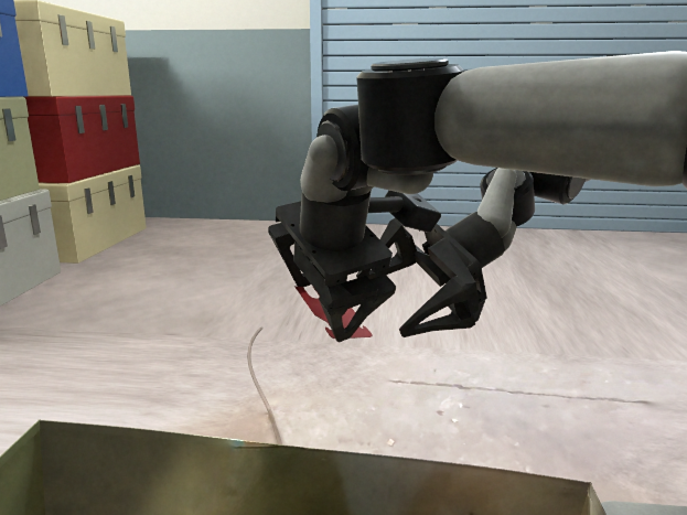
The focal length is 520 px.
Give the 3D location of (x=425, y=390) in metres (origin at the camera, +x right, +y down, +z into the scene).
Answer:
(0.220, 0.359, 1.406)

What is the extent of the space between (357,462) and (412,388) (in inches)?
32.64

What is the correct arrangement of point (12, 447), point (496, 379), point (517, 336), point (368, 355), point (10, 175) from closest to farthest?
point (12, 447)
point (496, 379)
point (368, 355)
point (517, 336)
point (10, 175)

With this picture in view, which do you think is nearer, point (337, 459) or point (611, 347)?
point (337, 459)

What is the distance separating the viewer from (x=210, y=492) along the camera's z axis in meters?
0.64

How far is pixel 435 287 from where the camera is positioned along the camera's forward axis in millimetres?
2151

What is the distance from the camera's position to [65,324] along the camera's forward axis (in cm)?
180.0

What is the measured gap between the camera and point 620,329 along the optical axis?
5.819 ft

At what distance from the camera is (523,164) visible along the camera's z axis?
0.901ft

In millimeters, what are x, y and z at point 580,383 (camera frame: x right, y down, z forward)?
(657, 348, 1444)

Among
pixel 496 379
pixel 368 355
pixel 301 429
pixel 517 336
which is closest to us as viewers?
pixel 301 429

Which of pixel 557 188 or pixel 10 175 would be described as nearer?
pixel 557 188

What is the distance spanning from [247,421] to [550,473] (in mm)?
695

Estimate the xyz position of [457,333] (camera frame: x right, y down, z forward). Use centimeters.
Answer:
(37.9, 25.3, 173.9)

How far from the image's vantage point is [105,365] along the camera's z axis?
153.4 centimetres

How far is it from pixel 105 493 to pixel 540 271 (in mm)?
2077

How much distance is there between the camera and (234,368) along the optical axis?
151.6cm

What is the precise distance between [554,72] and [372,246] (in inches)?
8.78

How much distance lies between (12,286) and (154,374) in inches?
36.58

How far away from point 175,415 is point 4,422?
15.91 inches

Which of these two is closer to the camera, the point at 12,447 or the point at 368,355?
the point at 12,447

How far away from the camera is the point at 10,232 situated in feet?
6.53

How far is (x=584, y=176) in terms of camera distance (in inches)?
10.41
